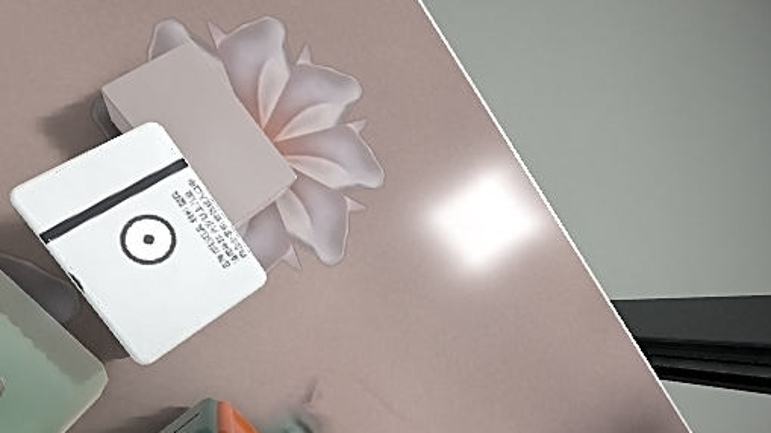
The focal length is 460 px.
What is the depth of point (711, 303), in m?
0.737
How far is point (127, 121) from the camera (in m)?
0.252
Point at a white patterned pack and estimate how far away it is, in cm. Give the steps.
Location: (97, 199)
Endpoints: (80, 155), (202, 328)
Size in the image = √((202 - 80)² + (328 - 155)²) = 212 px
Actual size ≈ 7.9 cm
Depth = focal length × actual size / size in the image = 460 × 7.9 / 212 = 17.1 cm
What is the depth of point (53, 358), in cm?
19.3
